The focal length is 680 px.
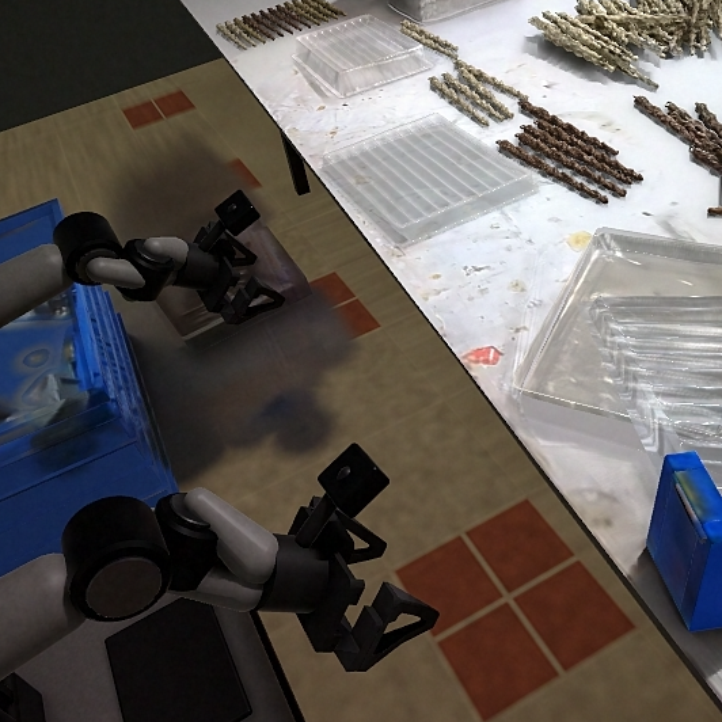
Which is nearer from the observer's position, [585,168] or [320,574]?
[320,574]

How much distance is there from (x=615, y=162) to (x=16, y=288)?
612mm

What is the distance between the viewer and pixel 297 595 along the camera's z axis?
50.4 cm

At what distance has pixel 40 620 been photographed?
0.422 meters

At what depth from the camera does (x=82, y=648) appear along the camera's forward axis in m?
0.949

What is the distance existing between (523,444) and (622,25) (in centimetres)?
64.6

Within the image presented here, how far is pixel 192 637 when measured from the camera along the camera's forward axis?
0.926 metres

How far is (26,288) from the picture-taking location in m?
0.709

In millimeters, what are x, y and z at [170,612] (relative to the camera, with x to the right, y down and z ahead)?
(-267, 352, 957)

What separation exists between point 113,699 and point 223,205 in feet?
2.132

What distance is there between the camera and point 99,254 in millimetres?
718

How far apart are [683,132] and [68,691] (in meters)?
0.994

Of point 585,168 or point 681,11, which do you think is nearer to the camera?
point 585,168

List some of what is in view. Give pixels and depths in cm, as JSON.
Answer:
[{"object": "clear plastic case tray", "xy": [387, 174], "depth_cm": 68.3}, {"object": "clear plastic case lid", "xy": [572, 372], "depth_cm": 43.1}]

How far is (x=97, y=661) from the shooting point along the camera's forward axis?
3.056 feet

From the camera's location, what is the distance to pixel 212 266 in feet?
2.731

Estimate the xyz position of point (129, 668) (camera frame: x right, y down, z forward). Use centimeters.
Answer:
(-30.7, 40.7, 90.9)

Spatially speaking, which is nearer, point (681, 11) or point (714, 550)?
point (714, 550)
